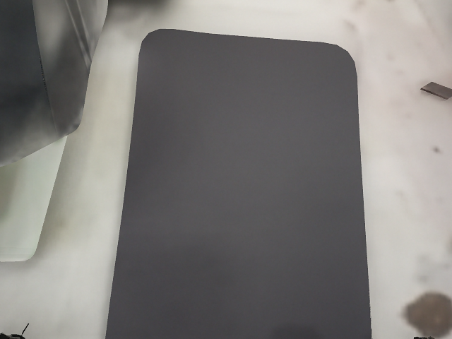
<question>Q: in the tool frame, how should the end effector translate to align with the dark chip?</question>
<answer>7.4 centimeters right, 5.8 centimeters up.</answer>
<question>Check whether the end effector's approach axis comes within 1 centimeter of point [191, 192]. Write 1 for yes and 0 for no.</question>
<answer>0</answer>
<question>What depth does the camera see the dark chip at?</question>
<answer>12.4 centimeters.</answer>
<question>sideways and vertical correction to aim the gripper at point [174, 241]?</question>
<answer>1.4 centimeters left, 1.6 centimeters up.</answer>
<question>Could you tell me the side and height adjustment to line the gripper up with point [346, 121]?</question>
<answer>4.1 centimeters right, 5.0 centimeters up.</answer>
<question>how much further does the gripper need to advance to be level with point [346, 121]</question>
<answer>4.9 centimeters.</answer>
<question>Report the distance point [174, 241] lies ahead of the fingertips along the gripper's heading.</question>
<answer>3.0 centimeters.</answer>
